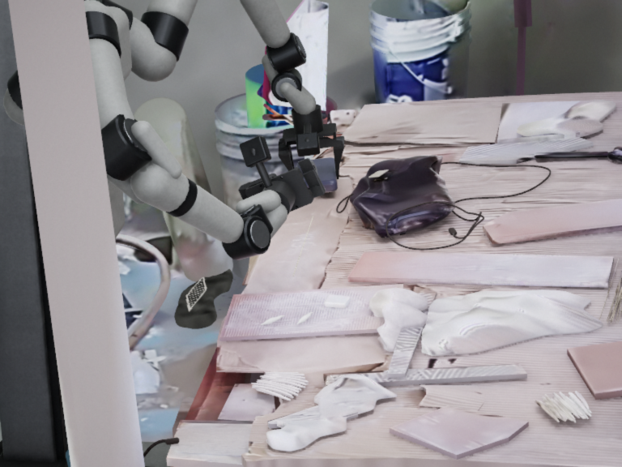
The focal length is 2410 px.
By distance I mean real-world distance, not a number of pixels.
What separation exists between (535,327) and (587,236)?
0.386 meters

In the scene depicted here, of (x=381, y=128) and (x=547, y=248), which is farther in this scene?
(x=381, y=128)

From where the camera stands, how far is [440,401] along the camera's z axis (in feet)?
12.421

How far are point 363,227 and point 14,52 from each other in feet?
2.482

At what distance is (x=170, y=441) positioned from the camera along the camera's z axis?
3.741m

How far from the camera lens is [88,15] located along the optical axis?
12.712 feet

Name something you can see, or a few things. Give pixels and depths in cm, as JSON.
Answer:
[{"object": "long pinkish board", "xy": [436, 265], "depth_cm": 420.4}, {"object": "white wavy strip", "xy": [291, 435], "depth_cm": 367.8}, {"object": "pale pink board", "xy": [534, 222], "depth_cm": 432.5}]

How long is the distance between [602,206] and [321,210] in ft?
1.766

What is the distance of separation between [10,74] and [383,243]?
2.455 feet

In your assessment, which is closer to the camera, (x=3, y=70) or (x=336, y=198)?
(x=3, y=70)

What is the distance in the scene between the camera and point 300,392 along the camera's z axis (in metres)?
3.893

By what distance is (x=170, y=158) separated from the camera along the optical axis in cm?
375.9

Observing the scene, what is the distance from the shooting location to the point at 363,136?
4888mm

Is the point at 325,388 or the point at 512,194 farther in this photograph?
the point at 512,194

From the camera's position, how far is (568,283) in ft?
13.406

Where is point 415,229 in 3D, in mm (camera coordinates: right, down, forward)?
(190, -7, 4373)

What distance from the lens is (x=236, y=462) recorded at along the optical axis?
367.8 cm

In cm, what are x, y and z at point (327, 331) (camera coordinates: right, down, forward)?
(2.8, 16.2, 400.7)
